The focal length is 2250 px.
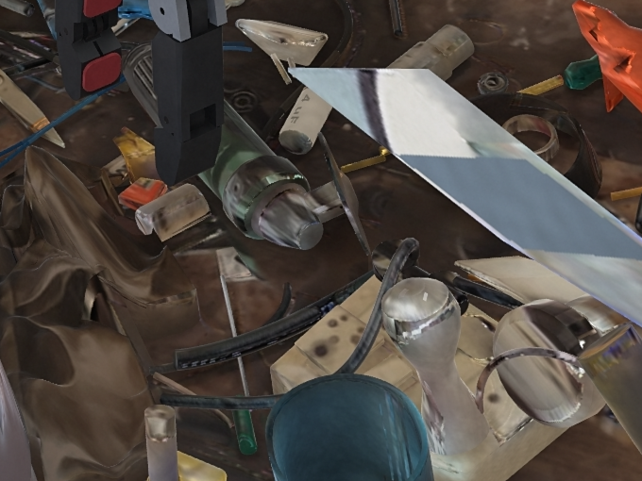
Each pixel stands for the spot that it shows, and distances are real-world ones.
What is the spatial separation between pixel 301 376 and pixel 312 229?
0.146m

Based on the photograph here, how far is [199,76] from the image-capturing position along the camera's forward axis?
163.1 cm

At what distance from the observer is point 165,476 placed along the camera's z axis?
142.7 cm

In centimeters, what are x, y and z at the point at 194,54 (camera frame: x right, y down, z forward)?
(-9.0, -13.4, 161.5)

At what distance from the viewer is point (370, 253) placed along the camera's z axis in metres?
1.750

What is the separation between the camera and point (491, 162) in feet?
4.316

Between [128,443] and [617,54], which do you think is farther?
[617,54]

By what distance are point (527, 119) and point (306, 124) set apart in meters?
0.181

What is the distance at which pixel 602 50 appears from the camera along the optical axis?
1.785 meters

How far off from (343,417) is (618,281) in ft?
0.928

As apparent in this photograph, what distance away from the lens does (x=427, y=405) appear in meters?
1.557

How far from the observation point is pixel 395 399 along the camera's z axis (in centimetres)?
151.6

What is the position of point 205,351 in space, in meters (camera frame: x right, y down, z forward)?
(-0.087, 0.083, 1.686)

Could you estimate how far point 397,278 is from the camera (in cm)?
158.7

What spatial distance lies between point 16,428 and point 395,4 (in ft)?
2.035

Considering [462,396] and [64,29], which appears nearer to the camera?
[462,396]

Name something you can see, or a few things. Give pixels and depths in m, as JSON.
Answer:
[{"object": "black rubber hose", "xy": [206, 356], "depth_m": 1.685}, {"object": "orange container", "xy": [636, 71], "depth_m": 1.777}, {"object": "green angle grinder", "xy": [252, 177], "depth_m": 1.741}]

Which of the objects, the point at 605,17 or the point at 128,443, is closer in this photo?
the point at 128,443
